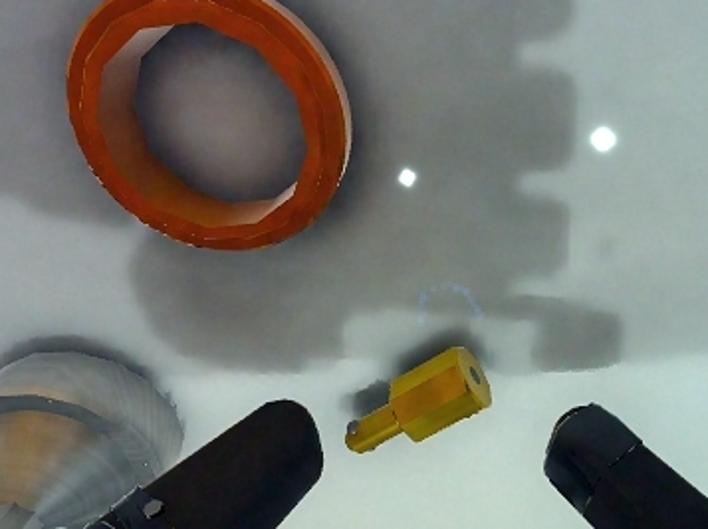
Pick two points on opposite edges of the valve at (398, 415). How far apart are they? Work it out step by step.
Actual size ≈ 3.5 cm
Edge pixels: (347, 443), (483, 370)
Size in the image = √((483 − 347)² + (443 − 370)²) = 154 px
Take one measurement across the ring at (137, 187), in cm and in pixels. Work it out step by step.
Actual size ≈ 4.5 cm
Edge pixels: (69, 113), (351, 113)
Size in the image = 351 − 69 = 282 px
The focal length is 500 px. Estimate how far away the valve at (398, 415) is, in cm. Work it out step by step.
Distance = focal length × actual size ÷ size in the image = 500 × 3.5 ÷ 154 = 11.4 cm
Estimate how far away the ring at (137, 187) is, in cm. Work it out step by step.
Distance = focal length × actual size ÷ size in the image = 500 × 4.5 ÷ 282 = 8.0 cm
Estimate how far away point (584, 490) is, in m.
0.087
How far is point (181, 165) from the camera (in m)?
0.094
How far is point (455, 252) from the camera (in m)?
0.103
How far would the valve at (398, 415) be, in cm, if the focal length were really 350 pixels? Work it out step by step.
Distance = focal length × actual size ÷ size in the image = 350 × 3.5 ÷ 154 = 8.0 cm
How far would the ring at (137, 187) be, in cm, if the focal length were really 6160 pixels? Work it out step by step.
Distance = focal length × actual size ÷ size in the image = 6160 × 4.5 ÷ 282 = 98.3 cm
